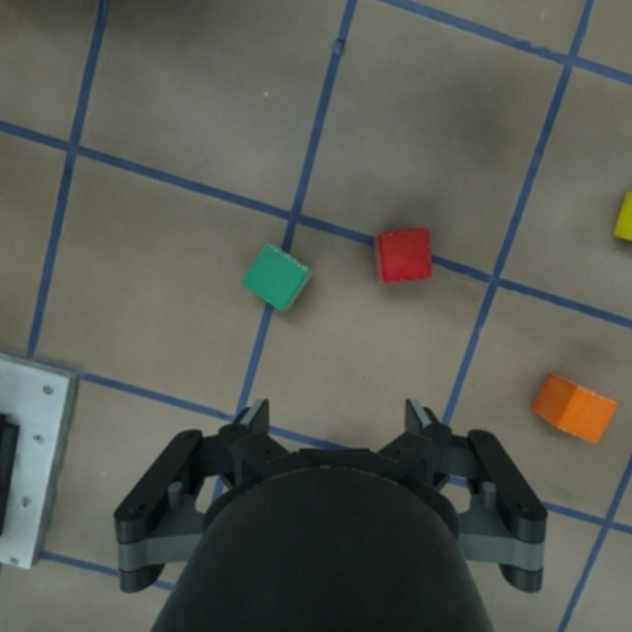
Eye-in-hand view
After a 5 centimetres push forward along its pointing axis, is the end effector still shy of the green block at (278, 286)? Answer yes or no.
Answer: Yes
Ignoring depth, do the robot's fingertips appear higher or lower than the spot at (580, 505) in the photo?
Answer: Higher
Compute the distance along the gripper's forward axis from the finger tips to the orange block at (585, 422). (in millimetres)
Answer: Roughly 122 millimetres
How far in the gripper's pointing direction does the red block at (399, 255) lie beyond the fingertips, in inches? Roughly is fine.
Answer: Roughly 5 inches
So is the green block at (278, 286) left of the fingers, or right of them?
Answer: Left
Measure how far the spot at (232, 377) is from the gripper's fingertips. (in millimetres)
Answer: Roughly 211 millimetres
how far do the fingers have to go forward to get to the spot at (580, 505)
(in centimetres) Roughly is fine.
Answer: Roughly 17 centimetres
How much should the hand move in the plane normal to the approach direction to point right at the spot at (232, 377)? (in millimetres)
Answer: Left by 126 millimetres and down by 31 millimetres
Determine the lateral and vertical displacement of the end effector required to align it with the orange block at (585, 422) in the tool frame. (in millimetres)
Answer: Right by 257 millimetres and down by 66 millimetres
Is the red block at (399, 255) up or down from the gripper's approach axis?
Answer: Up
